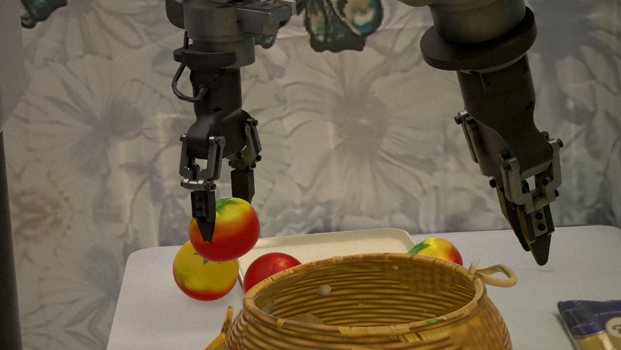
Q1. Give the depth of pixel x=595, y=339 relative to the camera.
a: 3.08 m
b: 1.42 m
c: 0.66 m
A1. b

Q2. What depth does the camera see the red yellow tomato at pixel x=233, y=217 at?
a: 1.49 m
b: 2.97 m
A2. a

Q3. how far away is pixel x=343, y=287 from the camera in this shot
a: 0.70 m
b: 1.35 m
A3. b

